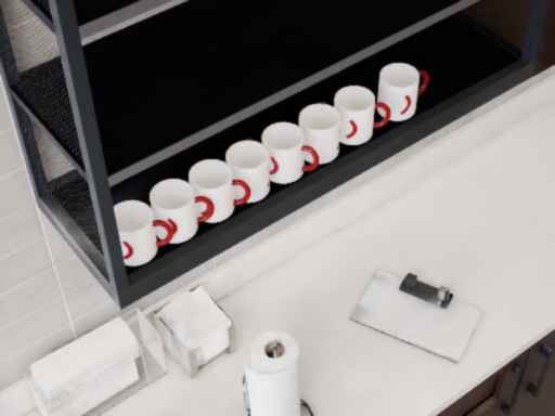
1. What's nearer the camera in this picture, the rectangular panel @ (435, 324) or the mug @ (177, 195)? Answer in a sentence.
The mug is the nearer one.
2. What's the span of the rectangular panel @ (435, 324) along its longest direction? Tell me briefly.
Estimated 0.30 m.
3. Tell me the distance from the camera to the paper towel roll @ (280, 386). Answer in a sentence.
It's 2.05 m away.
